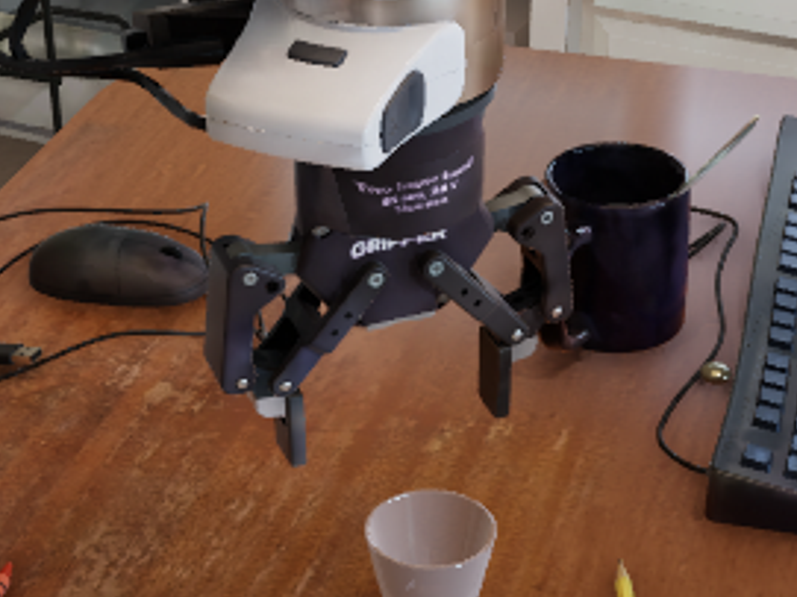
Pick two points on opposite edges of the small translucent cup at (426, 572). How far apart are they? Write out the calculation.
Actual size ≈ 4.7 cm
Edges: (377, 572), (484, 572)
Size in pixels = 484 - 377 = 107 px
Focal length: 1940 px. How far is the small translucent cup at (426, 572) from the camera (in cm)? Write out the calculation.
Depth = focal length * actual size / size in pixels = 1940 * 4.7 / 107 = 85.2 cm
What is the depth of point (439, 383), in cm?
107.1
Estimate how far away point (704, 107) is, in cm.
139.7
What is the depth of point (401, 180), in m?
0.715
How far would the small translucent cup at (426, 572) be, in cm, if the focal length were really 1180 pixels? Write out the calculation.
Depth = focal length * actual size / size in pixels = 1180 * 4.7 / 107 = 51.8 cm
